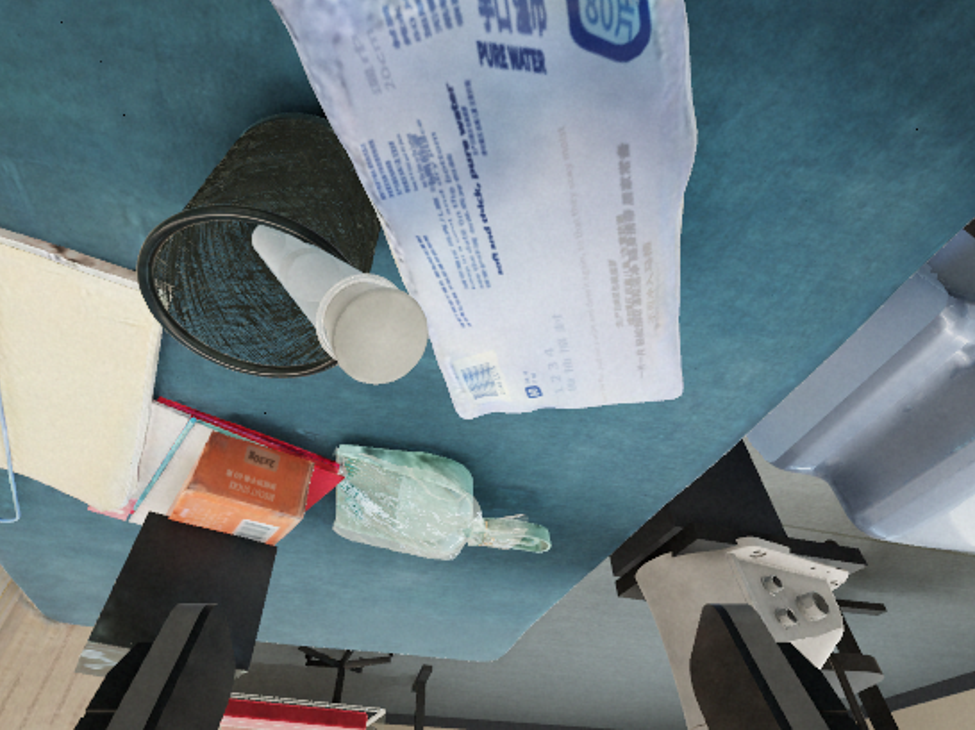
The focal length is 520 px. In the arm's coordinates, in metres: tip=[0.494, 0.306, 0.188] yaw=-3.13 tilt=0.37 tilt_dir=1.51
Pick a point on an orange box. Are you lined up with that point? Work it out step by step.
Orange box: at (263, 475)
Spot straight below the gripper: (464, 260)
Gap right in the picture ≈ -0.152 m
Gap up in the picture ≈ -0.262 m
Picture right, in the arm's axes = (cos(yaw), sin(yaw)) = (cos(-3.13), sin(-3.13)) = (-1.000, -0.012)
Picture up, in the arm's axes = (-sin(yaw), cos(yaw)) = (0.012, -1.000)
Move = gap right × picture right + gap up × picture up = -0.152 × (-1.000, -0.012) + (-0.262) × (0.012, -1.000) = (0.149, 0.264) m
Goal = tip + move = (0.494, 0.306) + (0.149, 0.264) = (0.643, 0.570) m
Length of the move = √(0.149² + 0.264²) = 0.303 m
Lined up (within 0.02 m)? 0.303 ≥ 0.02, so no
